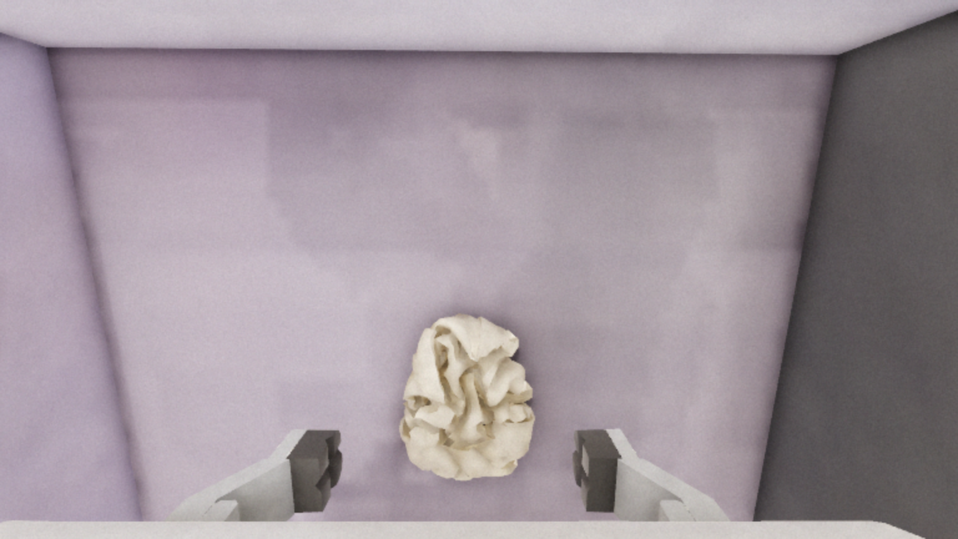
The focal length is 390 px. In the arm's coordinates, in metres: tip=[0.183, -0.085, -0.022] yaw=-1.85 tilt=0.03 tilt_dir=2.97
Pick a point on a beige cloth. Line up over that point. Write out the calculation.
Beige cloth: at (437, 392)
Where the gripper would land: (463, 371)
Error right in the picture ≈ -0.011 m
Error up in the picture ≈ -0.007 m
Picture right, in the arm's axes = (cos(yaw), sin(yaw)) = (cos(-1.85), sin(-1.85)) = (-0.276, -0.961)
Picture up, in the arm's axes = (-sin(yaw), cos(yaw)) = (0.961, -0.276)
Move = error right × picture right + error up × picture up = -0.011 × (-0.276, -0.961) + (-0.007) × (0.961, -0.276) = (-0.004, 0.013) m
Goal = tip + move = (0.183, -0.085) + (-0.004, 0.013) = (0.179, -0.072) m
Distance to move = √((-0.004)² + 0.013²) = 0.014 m
Already lined up (within 0.02 m)? 0.014 < 0.02, so yes
